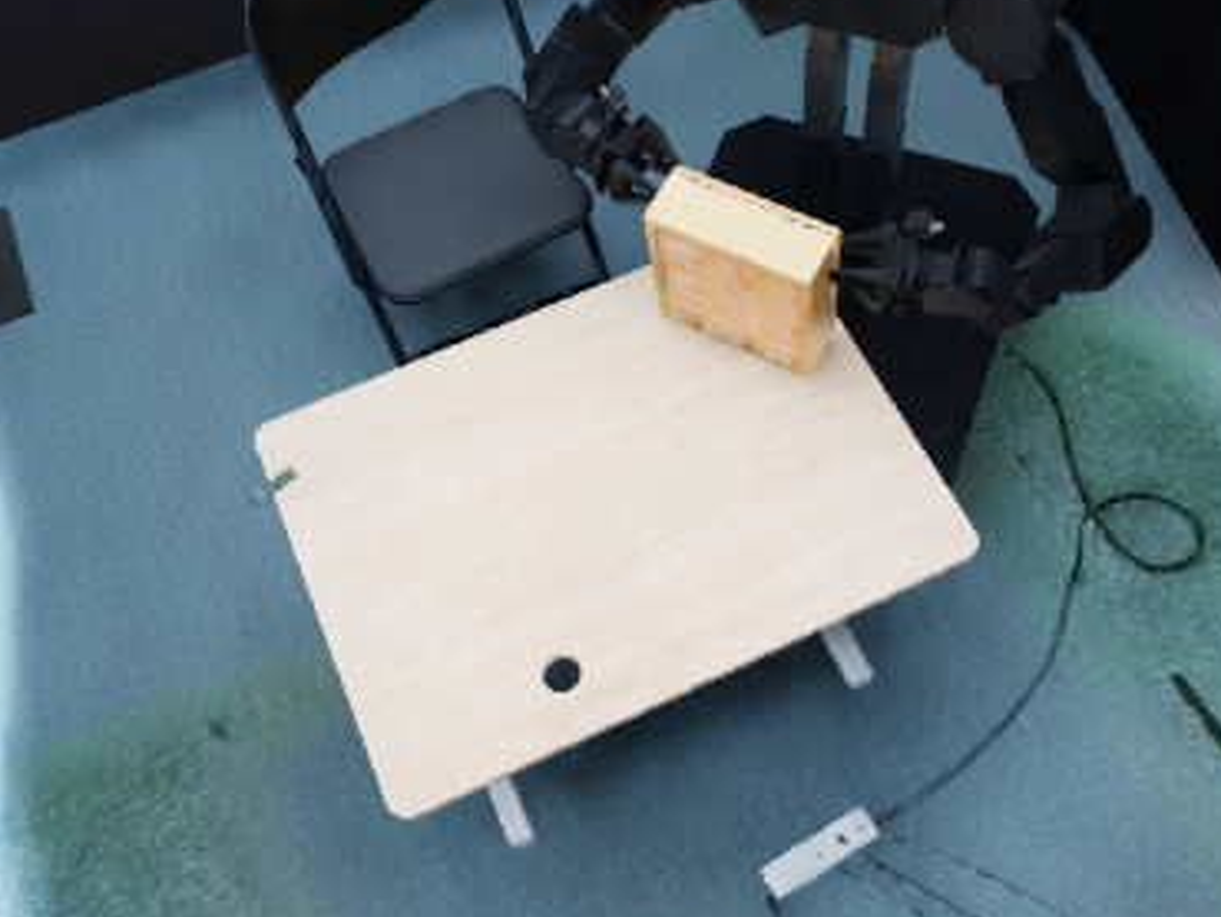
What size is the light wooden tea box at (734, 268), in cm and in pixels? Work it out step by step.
Actual size ≈ 26.7 cm
Endpoints: (645, 233), (836, 309)
Size in pixels = √((836 - 645)² + (309 - 233)²) = 206 px
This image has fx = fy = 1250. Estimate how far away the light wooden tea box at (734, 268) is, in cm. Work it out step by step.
Depth = focal length · actual size / size in pixels = 1250 · 26.7 / 206 = 162.0 cm
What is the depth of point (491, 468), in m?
1.669
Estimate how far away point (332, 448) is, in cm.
169.4
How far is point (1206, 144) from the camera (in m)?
2.190
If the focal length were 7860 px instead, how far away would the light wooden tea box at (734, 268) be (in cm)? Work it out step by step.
Depth = focal length · actual size / size in pixels = 7860 · 26.7 / 206 = 1018.7 cm
